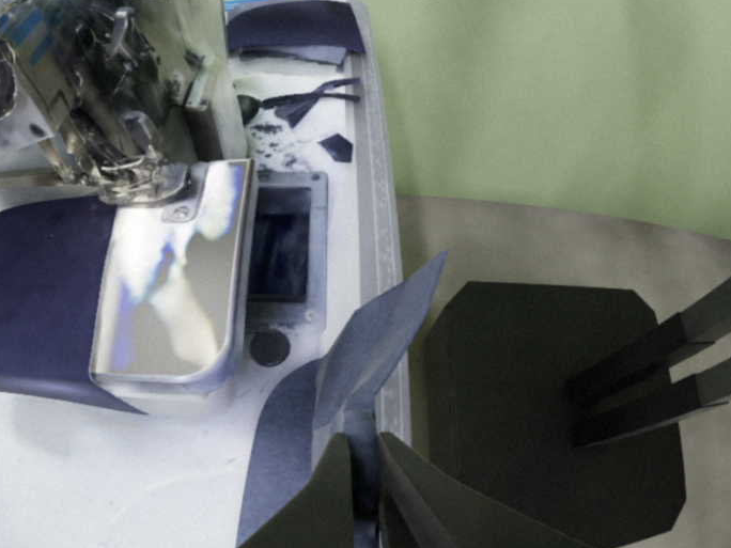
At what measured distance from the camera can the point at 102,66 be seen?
0.440ft

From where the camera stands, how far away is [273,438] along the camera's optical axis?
9.08 inches

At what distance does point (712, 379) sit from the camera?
42.0cm

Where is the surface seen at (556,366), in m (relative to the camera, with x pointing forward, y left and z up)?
(0.819, -0.413, -0.188)

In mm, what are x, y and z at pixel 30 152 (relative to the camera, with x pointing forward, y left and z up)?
(149, 157, 64)

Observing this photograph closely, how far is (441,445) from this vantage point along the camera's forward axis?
0.81 metres

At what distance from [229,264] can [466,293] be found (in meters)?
0.77

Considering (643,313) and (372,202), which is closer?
(372,202)

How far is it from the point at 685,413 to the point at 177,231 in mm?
660

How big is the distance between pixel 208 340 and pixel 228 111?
175 mm

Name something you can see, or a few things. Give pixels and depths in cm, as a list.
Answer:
- dark navy fabric panel (278, 27): 44.7 cm
- dark blue fabric panel (8, 276): 14.9 cm

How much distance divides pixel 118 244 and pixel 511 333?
2.667 feet

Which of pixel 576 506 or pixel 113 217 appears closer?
pixel 113 217

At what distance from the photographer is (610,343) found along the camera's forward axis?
33.94 inches

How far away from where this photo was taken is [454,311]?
85.9 centimetres

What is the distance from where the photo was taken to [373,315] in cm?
20.2

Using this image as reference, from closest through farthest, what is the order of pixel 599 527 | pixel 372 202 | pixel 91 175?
pixel 91 175
pixel 372 202
pixel 599 527

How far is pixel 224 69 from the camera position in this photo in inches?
9.49
